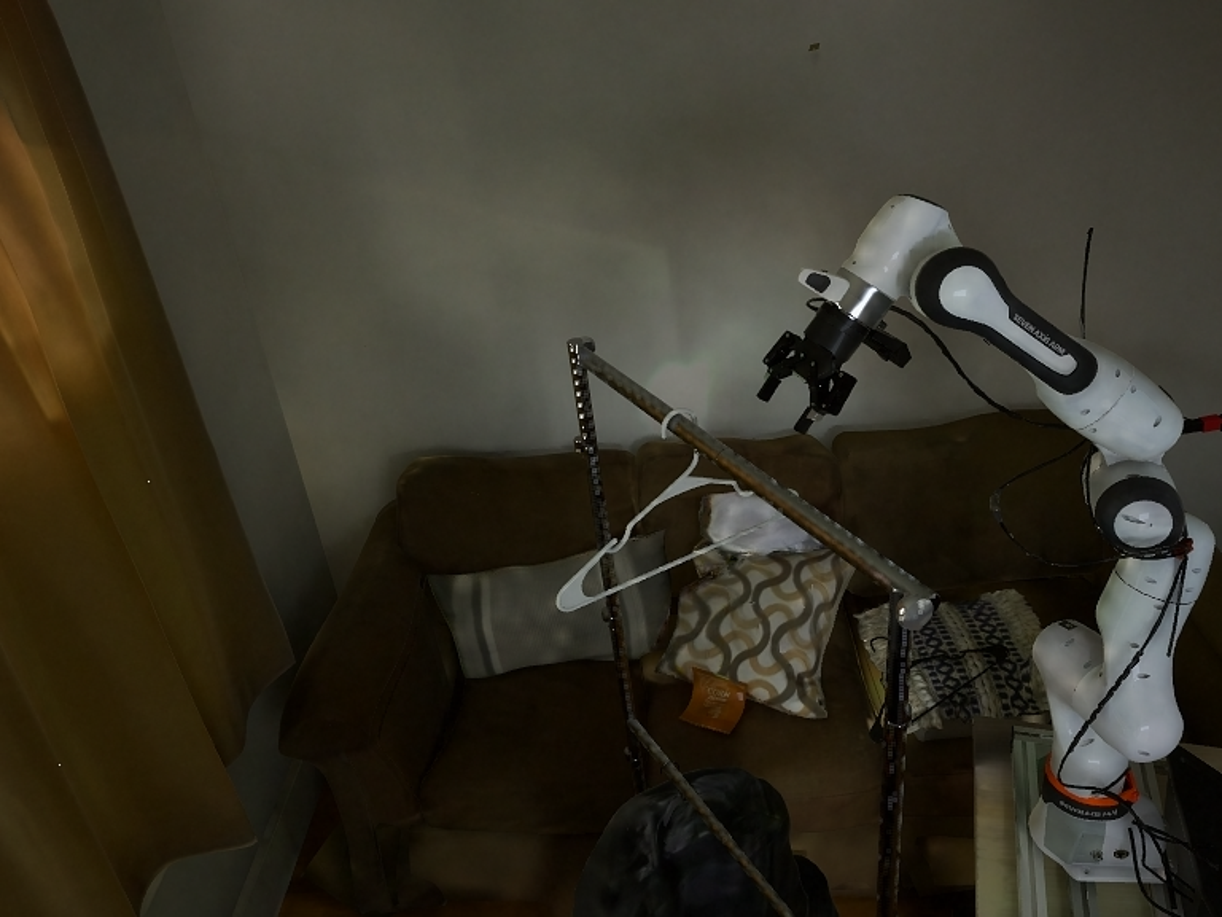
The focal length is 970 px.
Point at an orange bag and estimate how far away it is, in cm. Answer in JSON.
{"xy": [723, 709], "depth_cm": 235.6}
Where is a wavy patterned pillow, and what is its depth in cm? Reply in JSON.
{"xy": [723, 616], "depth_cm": 240.6}
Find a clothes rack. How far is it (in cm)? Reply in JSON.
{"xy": [910, 608], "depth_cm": 87.1}
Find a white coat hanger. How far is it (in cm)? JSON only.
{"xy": [572, 599], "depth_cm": 129.4}
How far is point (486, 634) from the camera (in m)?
2.599
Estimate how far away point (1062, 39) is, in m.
2.322
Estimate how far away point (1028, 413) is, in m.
2.705
